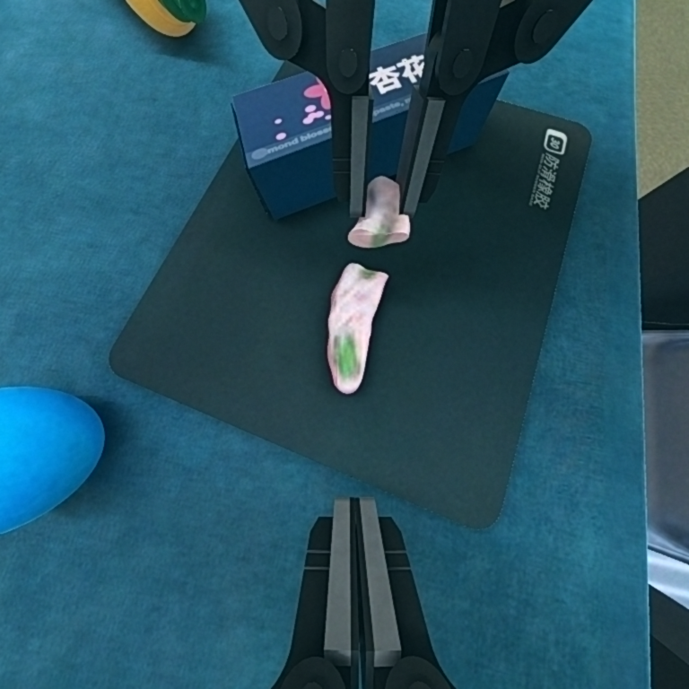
### Compared with the jaws, is the surface at column 9, row 668 on the left or the right?
left

### Looking at this frame, how far are the fingertips from the surface at column 540, row 531 in centimeters? No need to be exact. Number only.
12

### Distance of the surface at column 338, row 78 from the gripper fingertips in centimeters? No need to be exact. Number only.
14

